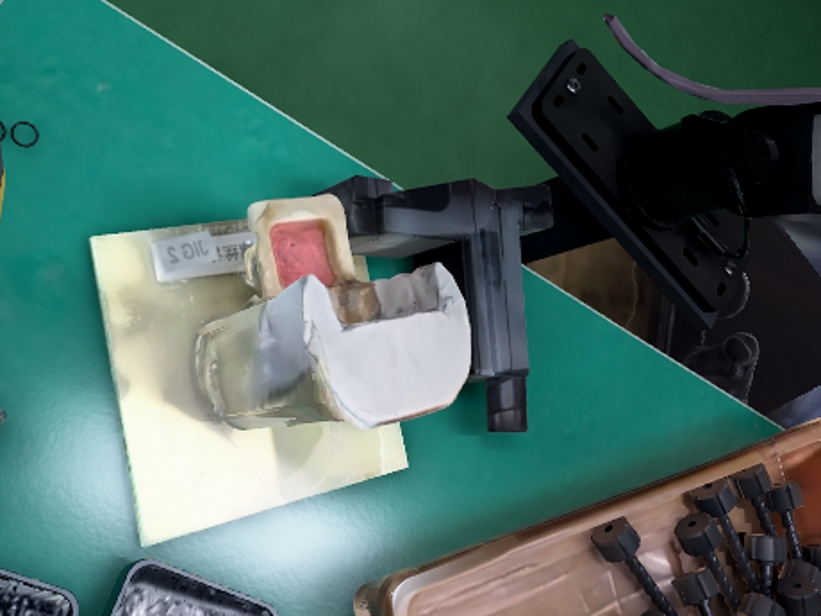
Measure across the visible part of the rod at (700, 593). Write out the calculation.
Real size ≈ 2.6 cm
Endpoints: (680, 603), (717, 585)
Size in the image = √((717 − 680)² + (603 − 585)²) = 41 px
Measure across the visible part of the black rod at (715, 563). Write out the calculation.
Real size ≈ 6.7 cm
Endpoints: (686, 516), (740, 605)
Size in the image = √((740 − 686)² + (605 − 516)²) = 104 px
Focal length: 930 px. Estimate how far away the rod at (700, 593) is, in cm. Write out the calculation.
Distance = focal length × real size / size in the image = 930 × 2.6 / 41 = 59.0 cm
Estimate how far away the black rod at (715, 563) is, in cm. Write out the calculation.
Distance = focal length × real size / size in the image = 930 × 6.7 / 104 = 59.9 cm
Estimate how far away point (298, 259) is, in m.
0.436
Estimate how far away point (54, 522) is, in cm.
42.5
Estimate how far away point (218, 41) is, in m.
1.340
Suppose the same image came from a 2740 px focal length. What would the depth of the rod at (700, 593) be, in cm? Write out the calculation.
Distance = focal length × real size / size in the image = 2740 × 2.6 / 41 = 173.8 cm
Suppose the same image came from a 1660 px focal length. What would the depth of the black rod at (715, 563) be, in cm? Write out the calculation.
Distance = focal length × real size / size in the image = 1660 × 6.7 / 104 = 106.9 cm
